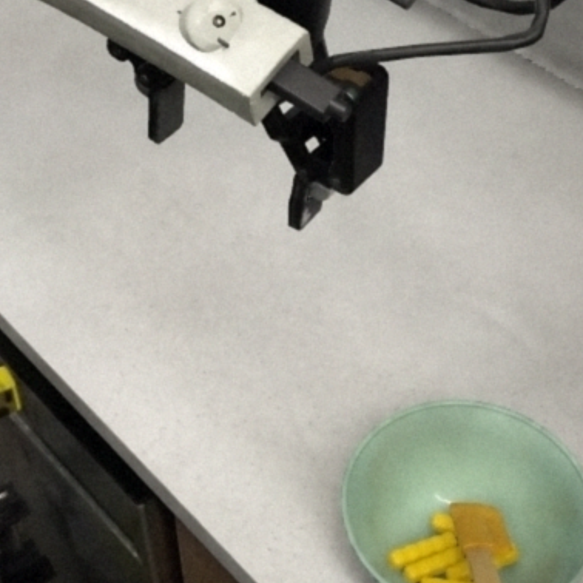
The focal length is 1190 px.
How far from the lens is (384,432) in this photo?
83.3 cm

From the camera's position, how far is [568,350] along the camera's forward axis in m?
0.985

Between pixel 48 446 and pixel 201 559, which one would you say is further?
pixel 48 446

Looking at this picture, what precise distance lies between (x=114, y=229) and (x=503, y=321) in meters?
0.357

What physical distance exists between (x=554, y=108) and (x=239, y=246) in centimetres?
36.4

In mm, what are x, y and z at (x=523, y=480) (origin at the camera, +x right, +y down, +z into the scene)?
(164, 133, 852)

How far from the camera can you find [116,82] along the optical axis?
48.25 inches

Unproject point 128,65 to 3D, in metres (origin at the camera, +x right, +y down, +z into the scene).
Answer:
(-0.172, -0.239, 1.245)

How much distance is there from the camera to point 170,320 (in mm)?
1009

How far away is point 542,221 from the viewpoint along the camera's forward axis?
1086mm

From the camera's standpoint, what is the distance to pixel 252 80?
0.409 m

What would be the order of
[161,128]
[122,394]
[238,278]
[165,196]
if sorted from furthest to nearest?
[165,196]
[238,278]
[122,394]
[161,128]

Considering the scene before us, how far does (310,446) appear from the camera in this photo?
0.923 meters

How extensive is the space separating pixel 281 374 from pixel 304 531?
0.475ft

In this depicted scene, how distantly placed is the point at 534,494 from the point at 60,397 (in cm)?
41.4

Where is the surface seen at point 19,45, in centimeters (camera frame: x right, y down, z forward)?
(-29.5, -26.7, 127.0)

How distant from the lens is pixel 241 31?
1.371 feet

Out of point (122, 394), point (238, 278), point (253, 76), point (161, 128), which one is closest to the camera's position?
point (253, 76)

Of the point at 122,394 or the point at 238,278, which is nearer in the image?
the point at 122,394

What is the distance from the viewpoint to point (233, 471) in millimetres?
909

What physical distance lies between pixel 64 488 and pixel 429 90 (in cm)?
53.8

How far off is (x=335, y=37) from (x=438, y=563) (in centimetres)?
64.1

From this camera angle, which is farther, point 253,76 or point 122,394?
point 122,394
